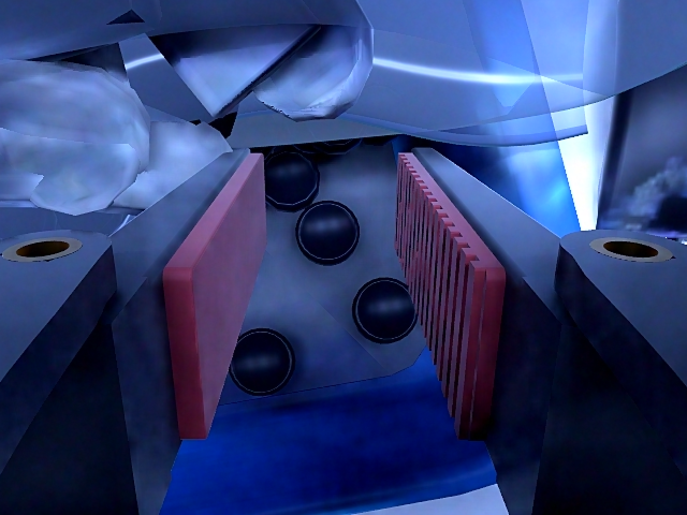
### Estimate the true distance between the small round black button located at (x=329, y=240) and the surface at (x=228, y=384).
(1) 0.044 m
(2) 0.157 m
(3) 0.083 m
1

### Straight-line distance, the surface at (x=282, y=262) to the surface at (x=454, y=403)?
(1) 0.085 m
(2) 0.048 m
(3) 0.152 m
(4) 0.271 m
1

### Compare the depth of the surface at (x=175, y=513) and the small round black button located at (x=329, y=240); which is closer to the camera?
(1) the small round black button located at (x=329, y=240)
(2) the surface at (x=175, y=513)
2

